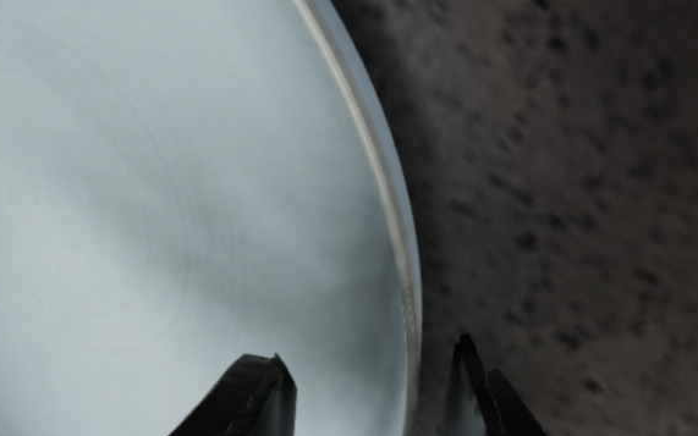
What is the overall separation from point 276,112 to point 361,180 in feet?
0.052

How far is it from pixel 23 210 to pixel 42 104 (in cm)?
2.5

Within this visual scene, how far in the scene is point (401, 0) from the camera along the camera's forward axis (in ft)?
0.387

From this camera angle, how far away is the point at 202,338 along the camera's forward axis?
16.2cm

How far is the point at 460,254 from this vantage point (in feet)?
0.427

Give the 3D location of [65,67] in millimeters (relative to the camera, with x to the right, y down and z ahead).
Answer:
(-47, -25, 150)

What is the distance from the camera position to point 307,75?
0.416 feet

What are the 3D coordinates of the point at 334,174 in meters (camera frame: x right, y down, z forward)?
(-0.002, -0.006, 0.132)

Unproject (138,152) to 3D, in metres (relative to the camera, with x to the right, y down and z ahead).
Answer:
(-0.035, -0.011, 0.150)

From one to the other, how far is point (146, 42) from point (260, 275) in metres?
0.041

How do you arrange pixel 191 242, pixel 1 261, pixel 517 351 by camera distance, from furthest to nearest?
pixel 1 261, pixel 191 242, pixel 517 351

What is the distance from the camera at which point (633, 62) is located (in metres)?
0.106

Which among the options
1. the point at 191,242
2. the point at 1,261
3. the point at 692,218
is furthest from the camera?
the point at 1,261

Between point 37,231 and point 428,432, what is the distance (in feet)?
0.272

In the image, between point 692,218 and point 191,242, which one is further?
point 191,242

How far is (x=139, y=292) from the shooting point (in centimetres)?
16.5

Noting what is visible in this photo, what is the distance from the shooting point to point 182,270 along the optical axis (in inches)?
6.17

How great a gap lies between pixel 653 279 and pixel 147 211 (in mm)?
84

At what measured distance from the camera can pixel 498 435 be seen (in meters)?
0.092

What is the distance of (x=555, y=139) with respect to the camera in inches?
4.54

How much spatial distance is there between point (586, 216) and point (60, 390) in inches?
4.85

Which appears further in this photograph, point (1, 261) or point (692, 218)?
point (1, 261)

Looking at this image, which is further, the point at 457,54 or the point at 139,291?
the point at 139,291
